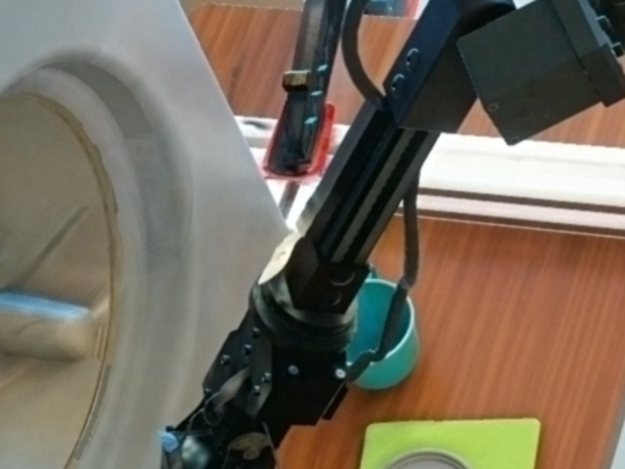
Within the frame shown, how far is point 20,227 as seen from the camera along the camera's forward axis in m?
1.126

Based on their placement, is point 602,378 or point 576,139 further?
point 576,139

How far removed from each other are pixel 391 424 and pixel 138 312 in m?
0.162

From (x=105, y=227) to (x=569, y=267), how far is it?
0.920 ft

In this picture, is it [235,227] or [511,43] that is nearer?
[511,43]

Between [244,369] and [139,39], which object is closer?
[244,369]

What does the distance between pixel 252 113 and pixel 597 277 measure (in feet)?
0.893

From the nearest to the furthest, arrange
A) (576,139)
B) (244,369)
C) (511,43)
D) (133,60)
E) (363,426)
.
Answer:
(511,43) → (244,369) → (133,60) → (363,426) → (576,139)

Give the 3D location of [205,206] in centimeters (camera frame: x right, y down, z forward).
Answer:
(-5.9, -1.5, 111.4)

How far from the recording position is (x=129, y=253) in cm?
110.8

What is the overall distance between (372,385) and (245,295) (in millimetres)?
89

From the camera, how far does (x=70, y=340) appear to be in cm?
110.4

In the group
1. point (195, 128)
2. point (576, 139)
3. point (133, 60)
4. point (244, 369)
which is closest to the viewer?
point (244, 369)

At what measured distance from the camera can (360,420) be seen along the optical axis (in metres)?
1.178

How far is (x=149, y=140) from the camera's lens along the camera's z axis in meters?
1.074

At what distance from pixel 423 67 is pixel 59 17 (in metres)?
0.243

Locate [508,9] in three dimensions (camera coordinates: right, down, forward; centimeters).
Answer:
(7.2, -8.3, 75.6)

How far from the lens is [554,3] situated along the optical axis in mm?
736

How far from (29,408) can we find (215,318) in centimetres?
11.5

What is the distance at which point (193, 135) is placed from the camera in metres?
1.092

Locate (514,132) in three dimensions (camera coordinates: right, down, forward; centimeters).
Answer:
(7.3, -3.7, 74.4)

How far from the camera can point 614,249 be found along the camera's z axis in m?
1.197

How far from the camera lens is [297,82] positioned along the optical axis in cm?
123.6
